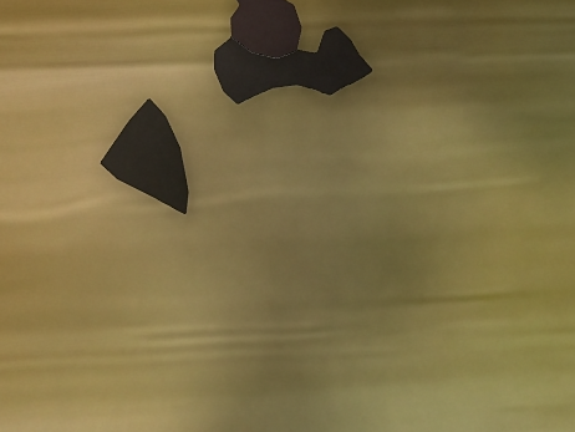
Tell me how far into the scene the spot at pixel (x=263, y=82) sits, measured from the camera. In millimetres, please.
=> 318 mm
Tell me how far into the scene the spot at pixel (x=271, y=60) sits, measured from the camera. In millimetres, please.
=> 319 mm
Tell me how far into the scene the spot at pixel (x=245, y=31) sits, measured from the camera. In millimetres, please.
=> 318 mm
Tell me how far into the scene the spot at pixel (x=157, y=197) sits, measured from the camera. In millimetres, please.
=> 315 mm
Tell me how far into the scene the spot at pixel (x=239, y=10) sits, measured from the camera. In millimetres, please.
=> 319 mm
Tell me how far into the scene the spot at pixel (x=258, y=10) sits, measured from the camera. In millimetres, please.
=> 319 mm
